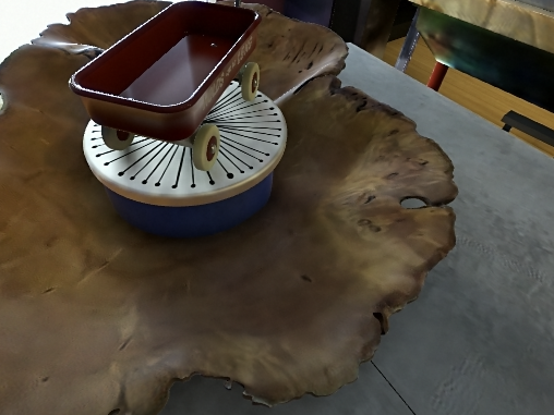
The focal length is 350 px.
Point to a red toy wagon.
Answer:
[172,51]

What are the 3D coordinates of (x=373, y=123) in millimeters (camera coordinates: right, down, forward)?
(54, -48, 195)

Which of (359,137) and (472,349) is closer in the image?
(472,349)

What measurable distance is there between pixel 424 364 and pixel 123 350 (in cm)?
12.5

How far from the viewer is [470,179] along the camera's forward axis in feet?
0.788

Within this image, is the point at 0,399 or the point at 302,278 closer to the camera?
the point at 0,399

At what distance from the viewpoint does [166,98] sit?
148 mm

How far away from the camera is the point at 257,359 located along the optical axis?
4.19 inches

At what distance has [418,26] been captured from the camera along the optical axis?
47.3 centimetres

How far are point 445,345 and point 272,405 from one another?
0.350 feet

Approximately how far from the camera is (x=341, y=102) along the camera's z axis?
0.675 feet

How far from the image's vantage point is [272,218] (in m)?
0.182

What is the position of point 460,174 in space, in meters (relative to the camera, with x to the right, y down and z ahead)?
(0.127, -0.023, 0.242)

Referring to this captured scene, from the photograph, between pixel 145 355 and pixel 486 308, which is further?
pixel 486 308

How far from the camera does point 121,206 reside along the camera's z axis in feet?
0.544

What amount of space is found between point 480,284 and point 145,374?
0.167 m

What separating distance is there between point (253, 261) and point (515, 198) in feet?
0.604

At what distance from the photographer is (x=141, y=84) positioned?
0.154 meters
